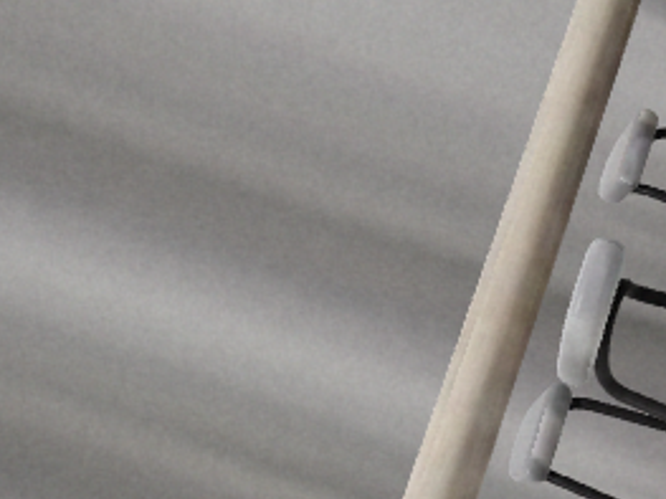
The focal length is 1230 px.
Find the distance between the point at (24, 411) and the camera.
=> 48.0cm.
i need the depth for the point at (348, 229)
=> 47.7cm.
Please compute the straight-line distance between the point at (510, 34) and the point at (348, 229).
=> 10.3cm.
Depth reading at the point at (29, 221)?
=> 44.5cm.
